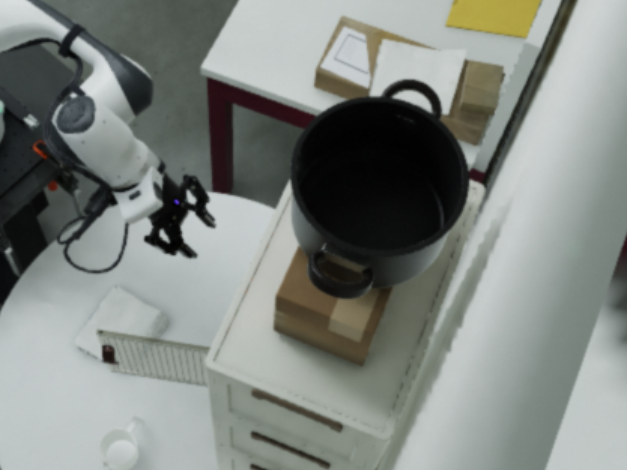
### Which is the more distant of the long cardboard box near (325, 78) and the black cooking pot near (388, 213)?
The long cardboard box.

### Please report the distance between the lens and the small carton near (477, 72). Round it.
Approximately 2.7m.

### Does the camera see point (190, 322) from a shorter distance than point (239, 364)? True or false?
False.

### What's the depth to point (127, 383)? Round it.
Approximately 2.4m.

